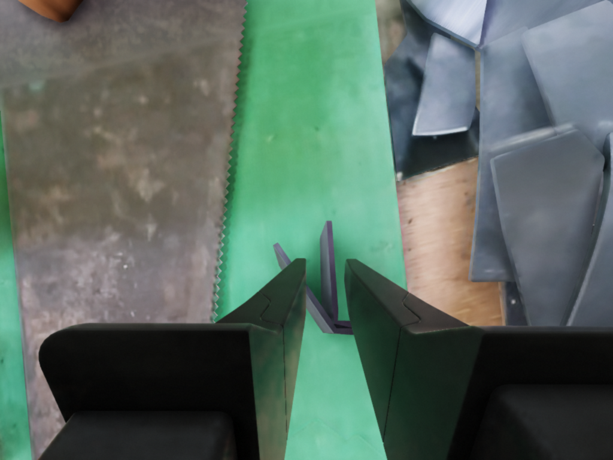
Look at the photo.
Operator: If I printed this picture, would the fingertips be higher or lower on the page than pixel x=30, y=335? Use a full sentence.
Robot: The fingertips are higher in the picture.
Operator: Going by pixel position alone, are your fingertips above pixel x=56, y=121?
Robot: No.
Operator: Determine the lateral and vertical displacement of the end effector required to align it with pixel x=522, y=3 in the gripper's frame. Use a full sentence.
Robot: To point right at pixel x=522, y=3, I need to shift 100 mm to the right and 110 mm up.
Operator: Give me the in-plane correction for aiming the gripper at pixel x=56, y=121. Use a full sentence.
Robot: To aim the arm at pixel x=56, y=121, jog it 139 mm to the left and 55 mm up.
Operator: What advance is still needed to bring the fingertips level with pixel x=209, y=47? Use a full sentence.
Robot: Pixel x=209, y=47 lies ahead of the gripper tips, along the gripper axis, by 78 mm.
